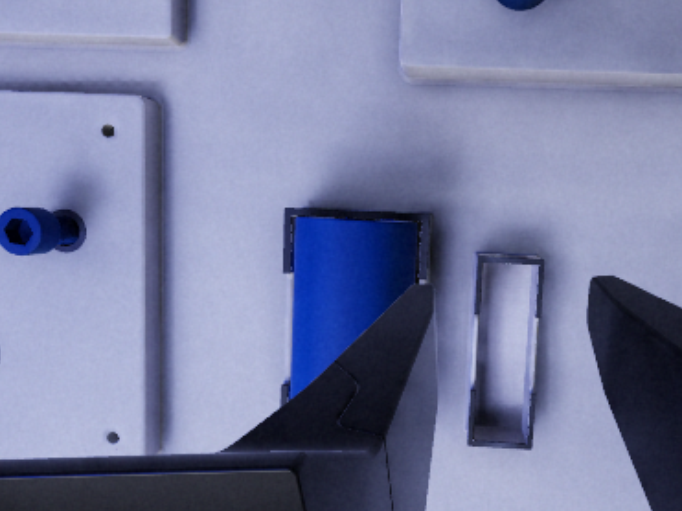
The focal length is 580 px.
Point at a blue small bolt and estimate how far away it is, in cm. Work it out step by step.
Pixel: (13, 238)
Edge pixels: (36, 208), (36, 253)
Apparent span = 253 − 208 = 45 px
Real span ≈ 1.2 cm
Depth = focal length × real span / apparent span = 580 × 1.2 / 45 = 15.5 cm
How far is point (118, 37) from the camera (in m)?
0.16
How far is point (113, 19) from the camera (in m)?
0.16
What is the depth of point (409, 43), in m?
0.15
